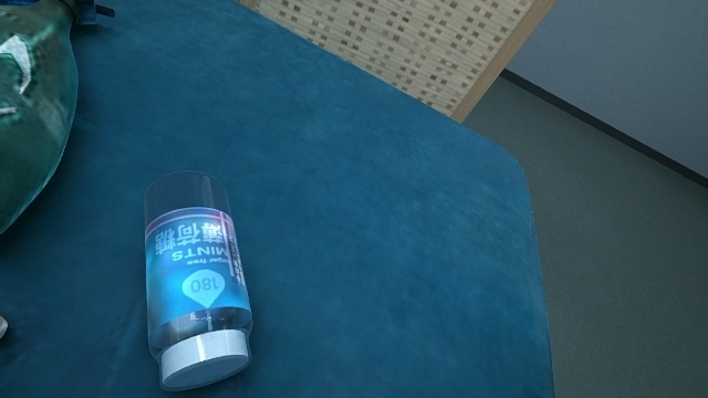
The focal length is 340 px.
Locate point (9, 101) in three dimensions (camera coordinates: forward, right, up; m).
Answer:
(0.179, -0.180, 0.051)

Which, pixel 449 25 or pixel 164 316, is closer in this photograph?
pixel 164 316

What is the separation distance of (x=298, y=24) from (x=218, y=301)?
1.989 ft

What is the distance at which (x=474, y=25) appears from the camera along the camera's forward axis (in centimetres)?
60.6

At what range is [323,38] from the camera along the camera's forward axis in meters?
0.654

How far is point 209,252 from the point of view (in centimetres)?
18.7

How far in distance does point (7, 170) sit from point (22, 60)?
0.076 meters

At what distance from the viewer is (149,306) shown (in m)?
0.174

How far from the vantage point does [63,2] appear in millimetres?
302

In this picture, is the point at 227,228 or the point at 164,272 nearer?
the point at 164,272

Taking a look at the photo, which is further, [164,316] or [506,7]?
[506,7]

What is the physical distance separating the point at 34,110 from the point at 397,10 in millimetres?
563

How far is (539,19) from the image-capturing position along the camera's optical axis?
0.583 meters

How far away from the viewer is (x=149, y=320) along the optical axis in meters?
0.171

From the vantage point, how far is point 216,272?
182 millimetres

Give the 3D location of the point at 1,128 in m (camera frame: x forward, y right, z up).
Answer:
(0.171, -0.176, 0.035)

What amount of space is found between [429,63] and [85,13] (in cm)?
52.9
